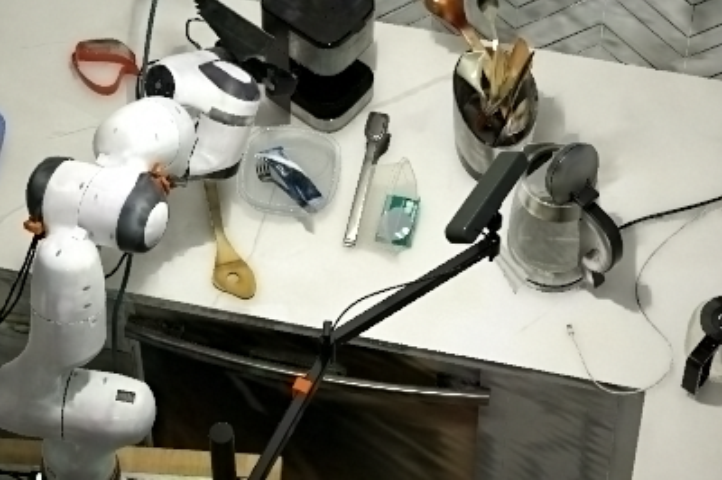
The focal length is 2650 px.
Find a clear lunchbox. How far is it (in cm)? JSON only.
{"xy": [262, 195], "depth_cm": 446.0}
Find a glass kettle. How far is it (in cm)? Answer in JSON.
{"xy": [549, 251], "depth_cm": 424.8}
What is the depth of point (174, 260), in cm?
438.5
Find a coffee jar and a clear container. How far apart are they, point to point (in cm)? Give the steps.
Coffee jar: pixel (721, 329), depth ≈ 418.6 cm
Clear container: pixel (388, 175), depth ≈ 436.1 cm
Gap in the image plane ≈ 57.0 cm
Depth gap = 436.1 - 418.6 = 17.5 cm
Distance = sqrt(gap in the image plane^2 + depth gap^2) = sqrt(57.0^2 + 17.5^2) = 59.6 cm
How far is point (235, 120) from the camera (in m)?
4.18
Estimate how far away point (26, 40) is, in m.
4.67
